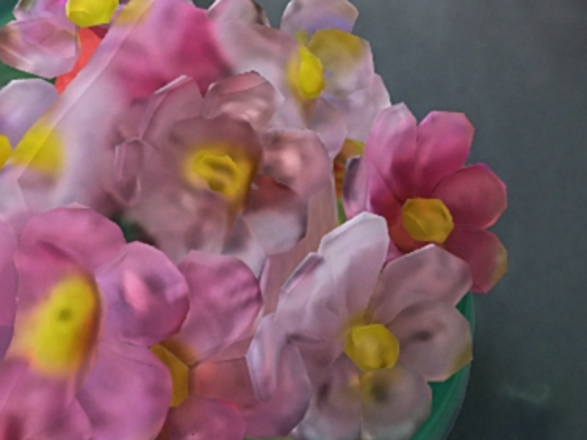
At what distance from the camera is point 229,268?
19.1cm

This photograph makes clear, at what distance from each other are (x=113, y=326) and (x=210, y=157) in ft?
0.101

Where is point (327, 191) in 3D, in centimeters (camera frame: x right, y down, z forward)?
(0.6, -0.5, 23.5)

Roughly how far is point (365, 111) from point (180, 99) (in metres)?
0.035

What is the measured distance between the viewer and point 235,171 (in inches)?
7.85

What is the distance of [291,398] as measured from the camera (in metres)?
0.190

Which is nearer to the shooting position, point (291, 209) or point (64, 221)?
point (64, 221)

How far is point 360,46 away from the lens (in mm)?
211

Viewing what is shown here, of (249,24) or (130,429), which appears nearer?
(130,429)

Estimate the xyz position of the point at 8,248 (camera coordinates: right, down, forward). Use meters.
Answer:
(-0.038, 0.004, 0.178)

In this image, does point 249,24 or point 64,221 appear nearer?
point 64,221

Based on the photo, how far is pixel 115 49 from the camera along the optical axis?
0.196m

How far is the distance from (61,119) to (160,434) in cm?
4.7

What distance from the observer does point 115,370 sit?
0.591 feet

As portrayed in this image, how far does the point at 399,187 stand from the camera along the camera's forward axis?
0.216 m

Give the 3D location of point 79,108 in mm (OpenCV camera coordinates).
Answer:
(-31, -16, 192)

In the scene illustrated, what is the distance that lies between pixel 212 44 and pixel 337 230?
0.035 metres

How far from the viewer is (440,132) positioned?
0.716 feet

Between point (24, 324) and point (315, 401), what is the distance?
0.154ft

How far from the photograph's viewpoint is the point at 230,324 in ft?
0.636

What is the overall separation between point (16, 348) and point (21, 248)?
0.045ft
